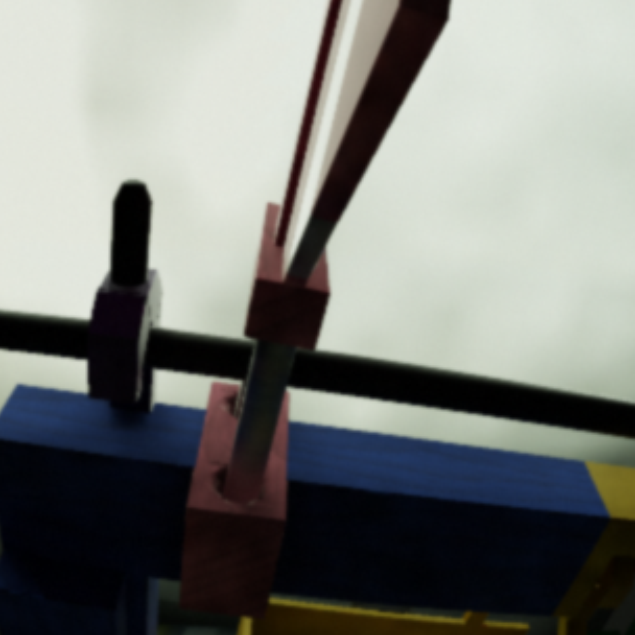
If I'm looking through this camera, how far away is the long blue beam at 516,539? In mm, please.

120

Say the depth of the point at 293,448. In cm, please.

12.1

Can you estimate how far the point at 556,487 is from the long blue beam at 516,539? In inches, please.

0.5

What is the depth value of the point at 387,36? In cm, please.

3.9

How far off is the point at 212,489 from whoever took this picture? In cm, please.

10.7

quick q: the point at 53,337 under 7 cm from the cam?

Nope.

